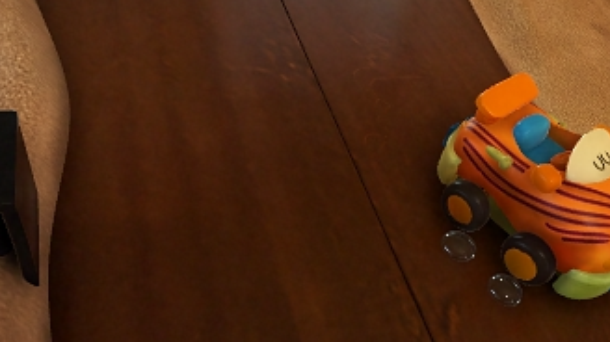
Distance from the orange toy near (588, 212) to point (53, 157)?
25.8 cm

Depth reading at the orange toy near (588, 212)?
26.9 cm

For this image, determine the depth of point (56, 246).
28.5 cm

Compare point (289, 12) with point (53, 157): which one is closer to the camera?
Point (53, 157)

Who's closer to the camera, point (49, 54) or point (238, 270)?
Point (238, 270)

What's the distance to point (175, 277) from the camera position?
28.1 cm

Please estimate how far point (49, 54) lies from point (60, 236).
11.7 cm

